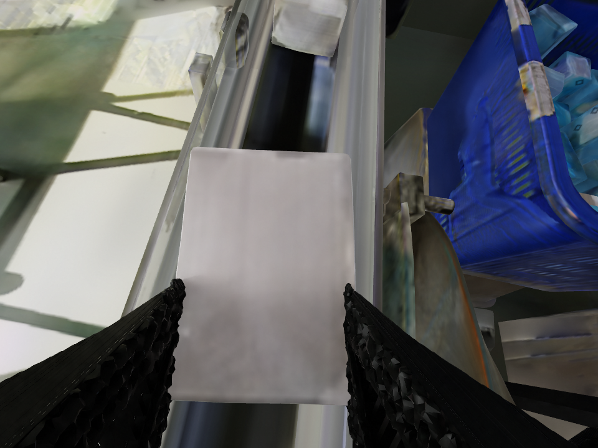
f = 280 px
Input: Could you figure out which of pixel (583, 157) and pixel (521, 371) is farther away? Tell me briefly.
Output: Pixel (521, 371), I'd say.
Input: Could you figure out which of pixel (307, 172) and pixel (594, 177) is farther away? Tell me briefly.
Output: Pixel (594, 177), I'd say.
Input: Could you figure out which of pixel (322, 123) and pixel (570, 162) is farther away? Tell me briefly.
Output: Pixel (570, 162), I'd say.
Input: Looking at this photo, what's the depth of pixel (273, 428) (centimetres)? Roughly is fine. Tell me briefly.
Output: 22 centimeters, roughly.
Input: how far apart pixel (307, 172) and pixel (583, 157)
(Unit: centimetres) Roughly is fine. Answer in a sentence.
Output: They're about 96 centimeters apart.
